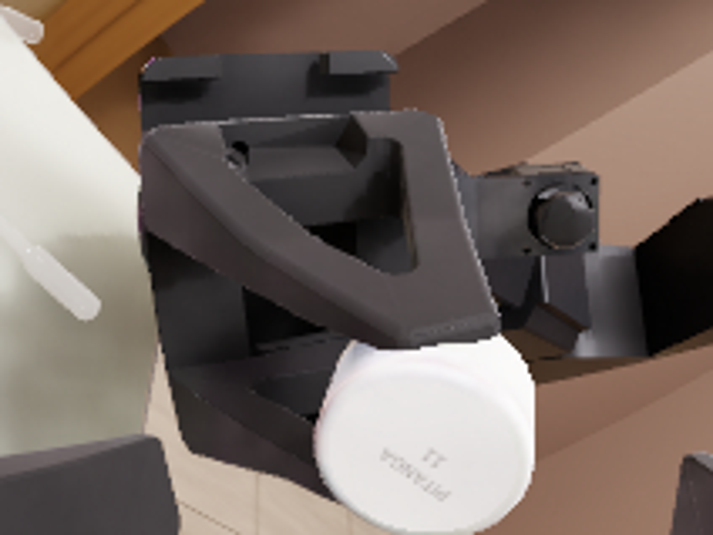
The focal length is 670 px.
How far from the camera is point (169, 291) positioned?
0.475 ft

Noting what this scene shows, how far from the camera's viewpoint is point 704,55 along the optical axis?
4.543ft

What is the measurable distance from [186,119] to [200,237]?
0.173 feet

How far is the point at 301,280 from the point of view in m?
0.094

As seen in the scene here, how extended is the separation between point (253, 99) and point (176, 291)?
51 millimetres

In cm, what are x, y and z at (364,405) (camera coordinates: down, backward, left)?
(1.7, -8.1, -0.1)

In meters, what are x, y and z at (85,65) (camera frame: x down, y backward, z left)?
(-0.400, -1.323, 0.599)

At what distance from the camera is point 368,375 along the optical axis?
0.080 m

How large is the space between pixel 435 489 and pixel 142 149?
0.278 feet

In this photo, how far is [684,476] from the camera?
2.60 inches

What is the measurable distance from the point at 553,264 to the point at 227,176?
290mm

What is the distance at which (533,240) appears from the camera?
199mm

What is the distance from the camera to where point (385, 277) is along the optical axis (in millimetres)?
94

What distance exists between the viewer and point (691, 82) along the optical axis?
1.431 m

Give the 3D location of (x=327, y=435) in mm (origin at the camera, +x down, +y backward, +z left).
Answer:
(21, -83, 4)

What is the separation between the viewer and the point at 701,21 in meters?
1.474

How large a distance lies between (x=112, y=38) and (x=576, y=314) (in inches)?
47.69
